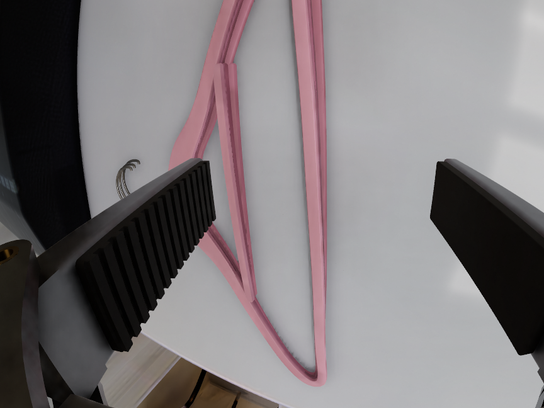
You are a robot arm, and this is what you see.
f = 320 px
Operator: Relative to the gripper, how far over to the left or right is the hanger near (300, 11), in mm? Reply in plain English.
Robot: That's 14 millimeters to the left.
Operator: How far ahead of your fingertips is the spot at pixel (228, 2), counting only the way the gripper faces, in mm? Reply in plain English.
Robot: 112 millimeters in the pointing direction.
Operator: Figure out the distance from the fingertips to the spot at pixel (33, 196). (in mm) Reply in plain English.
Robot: roughly 342 millimeters
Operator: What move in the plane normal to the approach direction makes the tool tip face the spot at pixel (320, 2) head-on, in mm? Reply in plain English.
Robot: That's 1 millimeter to the left and 87 millimeters up.
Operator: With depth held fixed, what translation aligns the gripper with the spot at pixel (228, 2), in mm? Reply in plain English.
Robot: The offset is 64 millimeters to the left and 94 millimeters up.
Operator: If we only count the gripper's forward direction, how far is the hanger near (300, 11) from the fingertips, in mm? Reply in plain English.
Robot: The hanger near (300, 11) is 96 millimeters ahead.
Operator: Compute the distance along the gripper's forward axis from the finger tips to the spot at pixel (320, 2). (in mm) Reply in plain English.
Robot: Approximately 104 millimeters.
